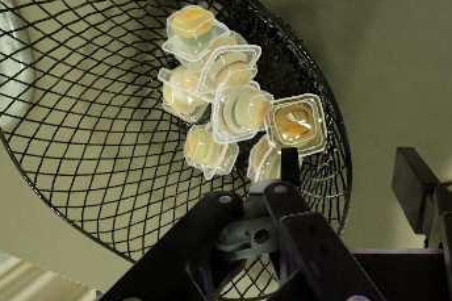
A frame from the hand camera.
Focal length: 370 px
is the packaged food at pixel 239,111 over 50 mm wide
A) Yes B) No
B)
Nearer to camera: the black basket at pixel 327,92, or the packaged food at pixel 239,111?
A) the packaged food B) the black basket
B)
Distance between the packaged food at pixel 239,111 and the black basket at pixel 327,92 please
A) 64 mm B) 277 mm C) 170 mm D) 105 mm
D)
